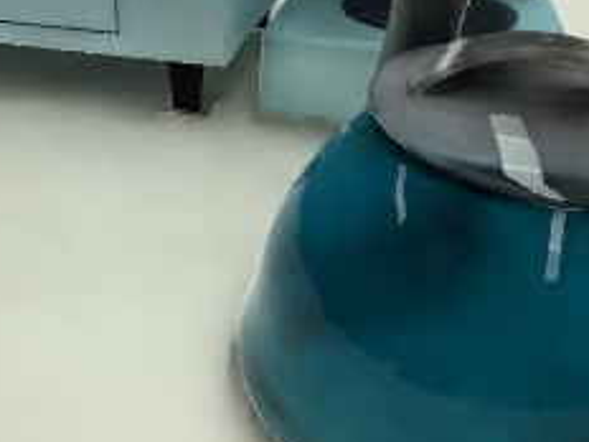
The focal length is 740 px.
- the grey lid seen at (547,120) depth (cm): 15
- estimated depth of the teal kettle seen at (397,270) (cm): 15
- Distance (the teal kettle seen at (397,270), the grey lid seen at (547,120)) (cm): 4
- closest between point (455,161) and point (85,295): point (455,161)
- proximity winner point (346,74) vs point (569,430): point (569,430)
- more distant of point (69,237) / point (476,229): point (69,237)
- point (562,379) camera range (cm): 14
